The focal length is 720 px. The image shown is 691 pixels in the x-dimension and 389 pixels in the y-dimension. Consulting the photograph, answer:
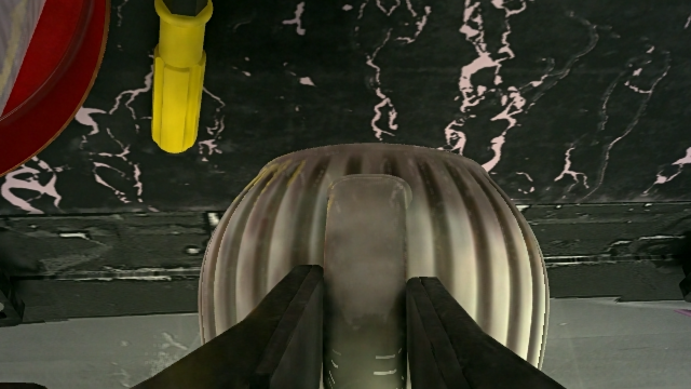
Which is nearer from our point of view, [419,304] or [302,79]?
[419,304]

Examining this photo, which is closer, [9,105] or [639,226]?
[9,105]

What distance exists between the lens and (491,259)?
179mm

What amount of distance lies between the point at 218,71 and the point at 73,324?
0.884ft

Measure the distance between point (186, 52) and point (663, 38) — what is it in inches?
7.74

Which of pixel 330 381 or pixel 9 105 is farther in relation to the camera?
pixel 9 105

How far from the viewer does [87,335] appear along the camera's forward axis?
50.5 cm

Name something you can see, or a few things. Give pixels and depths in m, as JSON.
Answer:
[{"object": "yellow screwdriver", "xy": [188, 75], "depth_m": 0.274}]

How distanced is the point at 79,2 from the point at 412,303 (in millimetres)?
191

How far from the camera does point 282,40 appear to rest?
288 mm

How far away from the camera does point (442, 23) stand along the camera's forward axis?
0.942 ft

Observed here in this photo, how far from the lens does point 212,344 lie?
101 millimetres

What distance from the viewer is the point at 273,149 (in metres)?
0.35

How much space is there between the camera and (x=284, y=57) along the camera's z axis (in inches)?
11.66

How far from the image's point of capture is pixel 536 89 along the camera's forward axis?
0.32 meters

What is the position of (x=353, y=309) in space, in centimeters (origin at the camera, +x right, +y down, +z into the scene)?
(0.2, 2.2, 13.7)

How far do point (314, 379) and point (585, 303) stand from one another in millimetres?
432

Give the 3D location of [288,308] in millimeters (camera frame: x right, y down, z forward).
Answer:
(-9, 18, 117)
